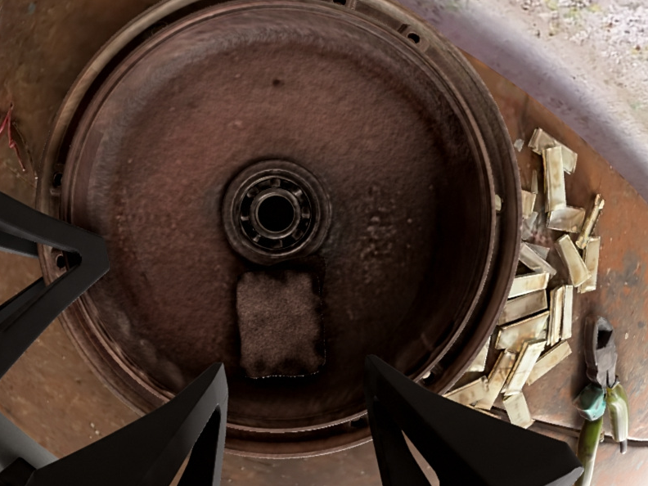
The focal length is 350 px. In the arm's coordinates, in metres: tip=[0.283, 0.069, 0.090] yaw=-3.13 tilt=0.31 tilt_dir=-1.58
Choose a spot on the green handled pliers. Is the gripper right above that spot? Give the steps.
Green handled pliers: at (594, 400)
Where the gripper would land: (292, 349)
Gap right in the picture ≈ 0.203 m
Gap up in the picture ≈ -0.081 m
Picture right, in the arm's axes = (cos(yaw), sin(yaw)) = (cos(-3.13), sin(-3.13)) = (-1.000, -0.012)
Picture up, in the arm's axes = (-sin(yaw), cos(yaw)) = (0.012, -1.000)
Move = gap right * picture right + gap up * picture up = 0.203 * (-1.000, -0.012) + (-0.081) * (0.012, -1.000) = (-0.204, 0.079) m
New position = tip + move = (0.283, 0.069) + (-0.204, 0.079) = (0.079, 0.148) m
Length of the move = sqrt((-0.204)^2 + 0.079^2) = 0.219 m
Lined up (within 0.02 m)? 0.219 >= 0.02, so no
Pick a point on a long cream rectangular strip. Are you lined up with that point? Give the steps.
Long cream rectangular strip: at (556, 172)
Where the gripper would land: (292, 349)
Gap right in the picture ≈ 0.154 m
Gap up in the picture ≈ 0.072 m
Picture right, in the arm's axes = (cos(yaw), sin(yaw)) = (cos(-3.13), sin(-3.13)) = (-1.000, -0.012)
Picture up, in the arm's axes = (-sin(yaw), cos(yaw)) = (0.012, -1.000)
Move = gap right * picture right + gap up * picture up = 0.154 * (-1.000, -0.012) + 0.072 * (0.012, -1.000) = (-0.153, -0.074) m
New position = tip + move = (0.283, 0.069) + (-0.153, -0.074) = (0.130, -0.005) m
Length of the move = sqrt((-0.153)^2 + (-0.074)^2) = 0.170 m
Lined up (within 0.02 m)? 0.170 >= 0.02, so no
